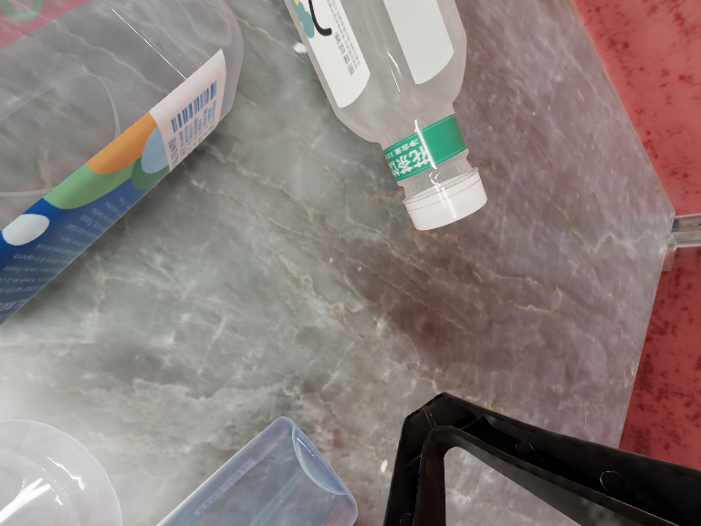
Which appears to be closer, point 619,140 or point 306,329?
point 306,329

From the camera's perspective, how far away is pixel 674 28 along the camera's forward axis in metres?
0.286

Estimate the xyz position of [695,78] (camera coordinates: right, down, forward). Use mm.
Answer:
(356, -190, 307)

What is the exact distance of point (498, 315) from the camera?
22.2cm

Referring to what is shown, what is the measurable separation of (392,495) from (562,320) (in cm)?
26.8

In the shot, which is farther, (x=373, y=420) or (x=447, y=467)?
(x=447, y=467)

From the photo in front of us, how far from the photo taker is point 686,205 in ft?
1.345

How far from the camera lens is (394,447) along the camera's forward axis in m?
0.174

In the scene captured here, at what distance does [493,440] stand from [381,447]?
12.5 cm

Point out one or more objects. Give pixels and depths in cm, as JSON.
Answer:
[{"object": "clear plastic bottle", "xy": [358, 59], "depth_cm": 12.4}]

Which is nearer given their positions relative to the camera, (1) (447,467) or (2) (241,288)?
(2) (241,288)

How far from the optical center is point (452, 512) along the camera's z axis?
0.193 meters

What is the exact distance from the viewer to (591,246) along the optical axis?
0.291 m

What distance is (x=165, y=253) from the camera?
0.405 ft

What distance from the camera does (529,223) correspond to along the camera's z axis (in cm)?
24.4

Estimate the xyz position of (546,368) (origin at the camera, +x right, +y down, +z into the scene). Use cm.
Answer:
(16.3, 8.8, 24.8)

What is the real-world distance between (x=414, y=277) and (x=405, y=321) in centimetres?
2.8

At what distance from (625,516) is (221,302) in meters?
0.134
